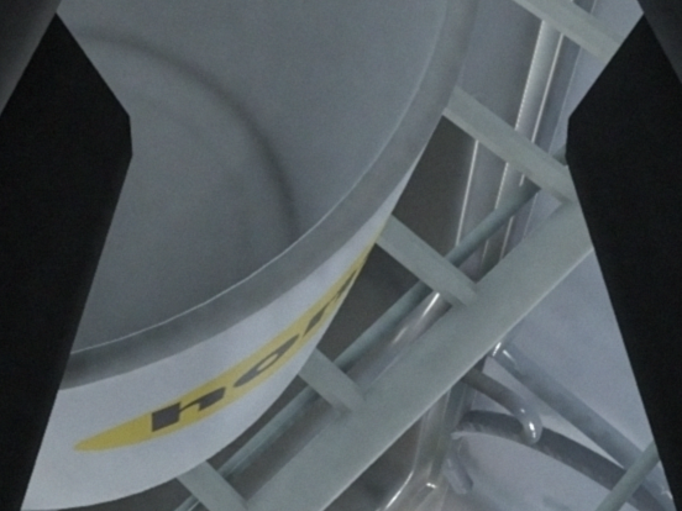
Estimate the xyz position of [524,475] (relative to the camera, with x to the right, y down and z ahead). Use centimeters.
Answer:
(17.3, 20.8, 136.9)

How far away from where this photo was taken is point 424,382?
0.804 feet

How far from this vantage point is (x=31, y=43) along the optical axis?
0.071 metres

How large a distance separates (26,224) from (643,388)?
3.4 centimetres

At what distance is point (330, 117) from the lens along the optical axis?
17.6cm

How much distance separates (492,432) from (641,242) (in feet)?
3.847

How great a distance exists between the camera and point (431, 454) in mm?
1387

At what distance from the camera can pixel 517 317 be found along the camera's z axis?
0.250 m

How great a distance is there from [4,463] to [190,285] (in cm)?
12.5

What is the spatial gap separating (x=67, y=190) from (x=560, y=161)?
0.596ft

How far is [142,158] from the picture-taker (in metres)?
0.197

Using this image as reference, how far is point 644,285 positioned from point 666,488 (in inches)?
36.35

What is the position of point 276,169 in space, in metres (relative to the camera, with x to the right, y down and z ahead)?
(-0.009, -0.012, 0.197)

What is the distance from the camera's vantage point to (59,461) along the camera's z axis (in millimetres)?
130

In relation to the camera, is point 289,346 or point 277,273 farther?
point 289,346

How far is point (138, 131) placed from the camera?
199mm

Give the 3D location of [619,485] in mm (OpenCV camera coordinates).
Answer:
(46, 38, 240)

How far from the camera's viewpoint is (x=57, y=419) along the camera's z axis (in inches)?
4.42
